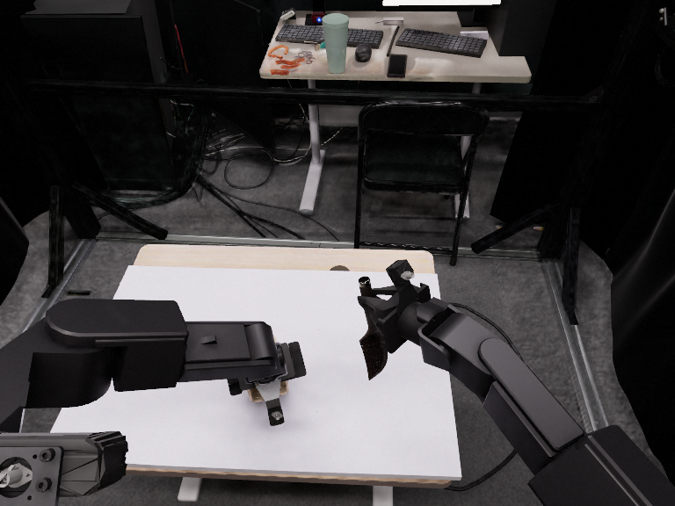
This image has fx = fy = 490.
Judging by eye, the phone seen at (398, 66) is 5.8 feet from the camera.
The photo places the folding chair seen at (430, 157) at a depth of 6.3 feet.
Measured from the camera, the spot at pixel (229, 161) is 8.7 feet away.
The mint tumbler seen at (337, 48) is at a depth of 5.5 feet.
